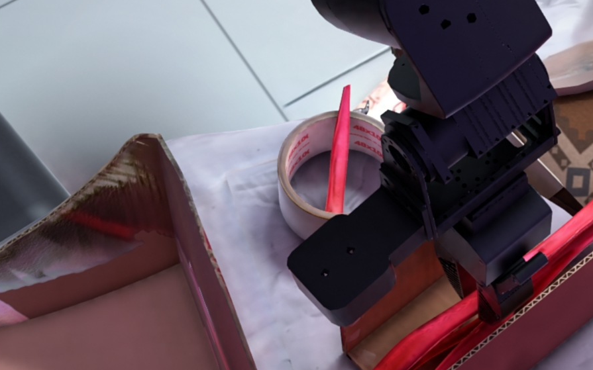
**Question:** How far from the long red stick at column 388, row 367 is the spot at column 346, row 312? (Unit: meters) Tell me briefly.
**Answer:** About 0.17 metres, straight-line.

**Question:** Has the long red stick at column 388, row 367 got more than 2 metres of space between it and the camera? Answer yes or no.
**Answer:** no

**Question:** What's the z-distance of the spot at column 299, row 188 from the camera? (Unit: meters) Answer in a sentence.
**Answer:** It's roughly 1.71 metres from the lens.

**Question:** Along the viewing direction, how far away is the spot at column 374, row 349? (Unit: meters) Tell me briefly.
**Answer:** Somewhere near 1.64 metres.

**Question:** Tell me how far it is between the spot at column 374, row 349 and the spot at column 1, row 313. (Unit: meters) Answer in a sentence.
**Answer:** I get 0.25 metres.

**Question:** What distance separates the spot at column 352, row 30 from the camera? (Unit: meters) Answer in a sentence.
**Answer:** The camera is 1.38 metres from the spot at column 352, row 30.

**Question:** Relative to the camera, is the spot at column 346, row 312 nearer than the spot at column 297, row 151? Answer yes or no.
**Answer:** yes

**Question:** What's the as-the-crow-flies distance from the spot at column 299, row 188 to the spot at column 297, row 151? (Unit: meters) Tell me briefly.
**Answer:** 0.03 metres or so.

